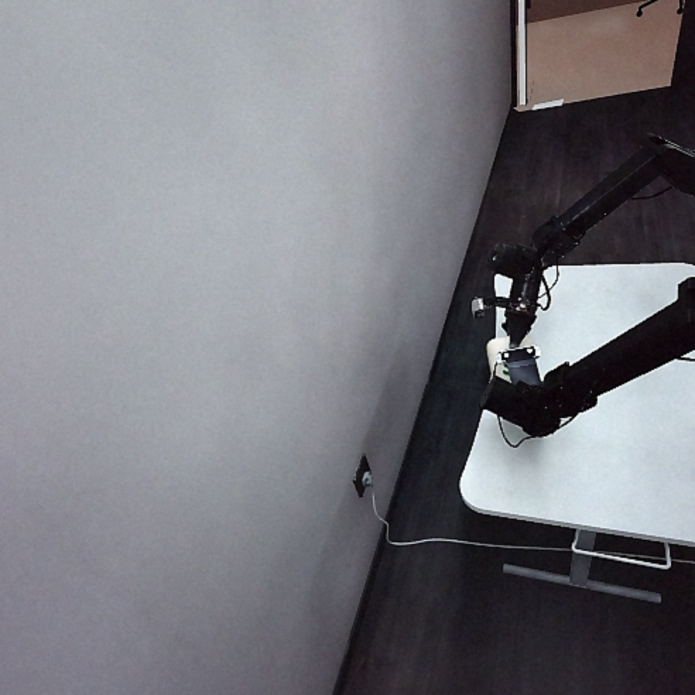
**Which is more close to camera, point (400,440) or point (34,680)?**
Point (34,680).

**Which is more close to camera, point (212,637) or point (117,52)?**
Point (117,52).

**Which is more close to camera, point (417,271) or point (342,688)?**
Point (342,688).

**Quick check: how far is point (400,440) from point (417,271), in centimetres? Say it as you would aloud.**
Fifty-eight centimetres.

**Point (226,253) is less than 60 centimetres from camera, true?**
No.

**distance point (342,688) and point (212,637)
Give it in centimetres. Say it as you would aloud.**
Sixty-nine centimetres.

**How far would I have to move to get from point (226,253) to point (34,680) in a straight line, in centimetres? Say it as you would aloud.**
Fifty-six centimetres.

